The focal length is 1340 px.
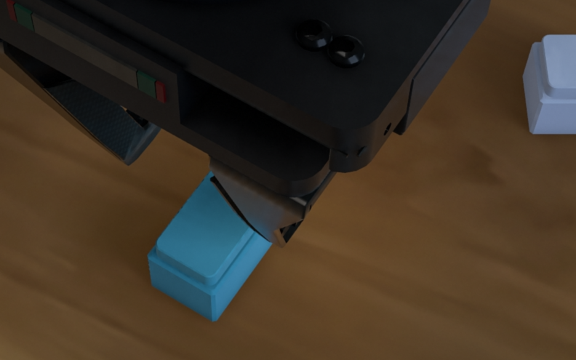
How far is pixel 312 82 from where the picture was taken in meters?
0.21

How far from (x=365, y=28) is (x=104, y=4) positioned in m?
0.04

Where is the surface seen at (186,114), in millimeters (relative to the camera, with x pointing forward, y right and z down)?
(232, -18, -11)

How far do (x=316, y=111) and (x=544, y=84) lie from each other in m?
0.16

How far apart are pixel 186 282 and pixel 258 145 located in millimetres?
103

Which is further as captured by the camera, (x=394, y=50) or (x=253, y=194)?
(x=253, y=194)

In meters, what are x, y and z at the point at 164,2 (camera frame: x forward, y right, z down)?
(0.220, -0.020, -0.029)

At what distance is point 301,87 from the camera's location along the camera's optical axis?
212 mm

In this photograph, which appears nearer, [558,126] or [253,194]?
[253,194]

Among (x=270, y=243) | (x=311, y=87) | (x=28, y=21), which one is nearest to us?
(x=311, y=87)

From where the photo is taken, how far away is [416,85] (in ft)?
0.72

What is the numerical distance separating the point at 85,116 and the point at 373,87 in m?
0.09

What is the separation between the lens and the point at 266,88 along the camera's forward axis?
0.693ft

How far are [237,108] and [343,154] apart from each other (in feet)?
0.09

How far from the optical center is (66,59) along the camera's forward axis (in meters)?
0.24

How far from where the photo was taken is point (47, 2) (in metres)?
0.23

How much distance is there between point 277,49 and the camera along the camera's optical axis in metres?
0.21

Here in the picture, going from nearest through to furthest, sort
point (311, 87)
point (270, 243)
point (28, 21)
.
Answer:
1. point (311, 87)
2. point (28, 21)
3. point (270, 243)

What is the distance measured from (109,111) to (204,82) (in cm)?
6.5

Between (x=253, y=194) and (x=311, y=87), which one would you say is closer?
(x=311, y=87)

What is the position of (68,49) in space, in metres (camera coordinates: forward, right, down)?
(0.233, -0.038, -0.023)

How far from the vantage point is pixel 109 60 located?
0.23 m

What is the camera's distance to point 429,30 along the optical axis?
21.8cm
